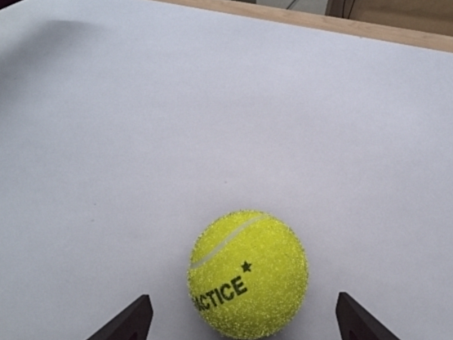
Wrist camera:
How far must I translate sideways so my jaws align with the spot at (286, 247)? Report lengths in centimetres. Tell me briefly. It comes to 2.1 centimetres right.
Q: lateral offset of the spot at (24, 296) from the end effector's fingertips. Report lengths in centimetres. Tell me briefly. Just about 14.9 centimetres left.
Distance between end-effector fingertips and the spot at (2, 81)? Report lengths in centimetres. Tell me briefly. The spot at (2, 81) is 40.1 centimetres away.
